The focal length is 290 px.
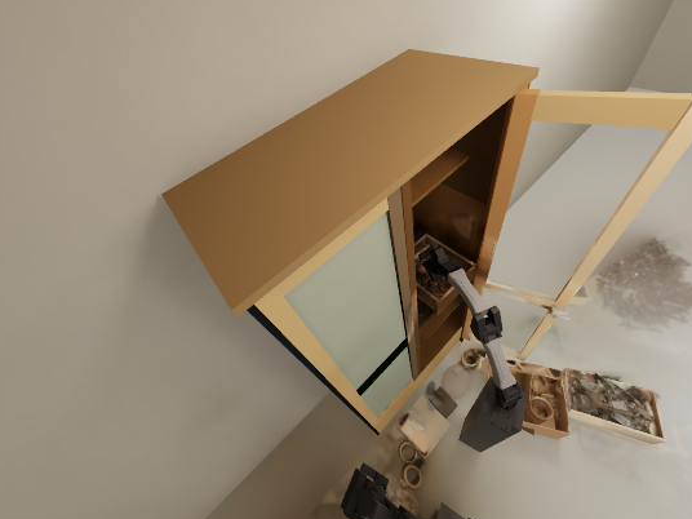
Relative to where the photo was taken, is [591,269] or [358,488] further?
[591,269]

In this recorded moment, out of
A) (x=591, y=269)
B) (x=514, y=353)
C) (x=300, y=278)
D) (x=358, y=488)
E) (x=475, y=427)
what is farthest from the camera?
(x=514, y=353)

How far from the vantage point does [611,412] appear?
201.5cm

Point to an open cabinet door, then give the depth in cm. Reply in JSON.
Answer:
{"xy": [550, 231], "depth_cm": 108.4}

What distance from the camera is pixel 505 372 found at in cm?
111.4

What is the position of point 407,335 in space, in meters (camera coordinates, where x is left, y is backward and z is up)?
(-0.283, -1.386, -0.341)

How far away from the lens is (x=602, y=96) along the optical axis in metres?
0.667

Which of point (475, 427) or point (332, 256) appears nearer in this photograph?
point (332, 256)

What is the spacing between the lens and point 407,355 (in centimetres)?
164.1

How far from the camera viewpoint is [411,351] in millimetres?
1603

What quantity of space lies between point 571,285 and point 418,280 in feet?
2.133

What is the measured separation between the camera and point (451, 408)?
2208 millimetres

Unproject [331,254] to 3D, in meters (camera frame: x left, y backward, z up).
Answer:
(0.033, -0.653, 0.012)

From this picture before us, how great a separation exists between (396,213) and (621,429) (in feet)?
7.513

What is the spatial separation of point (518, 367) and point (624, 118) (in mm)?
1991

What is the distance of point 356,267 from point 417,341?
0.976 metres

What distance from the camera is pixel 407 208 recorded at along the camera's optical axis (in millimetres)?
768

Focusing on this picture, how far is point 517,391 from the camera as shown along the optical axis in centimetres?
113.1
